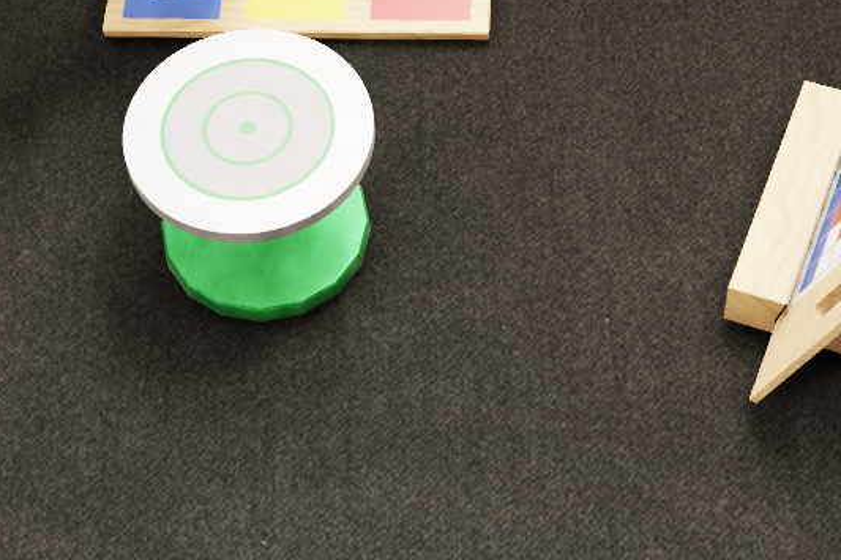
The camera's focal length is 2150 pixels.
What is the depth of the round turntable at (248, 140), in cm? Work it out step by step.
Actual span ≈ 14.3 cm
Endpoints: (240, 318), (254, 28)
Apparent span = √((254 − 240)² + (318 − 28)²) = 290 px
Depth = focal length × actual span / apparent span = 2150 × 14.3 / 290 = 106.0 cm
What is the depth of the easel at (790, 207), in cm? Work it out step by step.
Actual span ≈ 2.8 cm
Endpoints: (762, 197), (818, 217)
Apparent span = √((818 − 762)² + (217 − 197)²) = 59 px
Depth = focal length × actual span / apparent span = 2150 × 2.8 / 59 = 102.0 cm
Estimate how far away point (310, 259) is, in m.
1.071
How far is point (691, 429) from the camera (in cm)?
101.2
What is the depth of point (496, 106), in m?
1.129
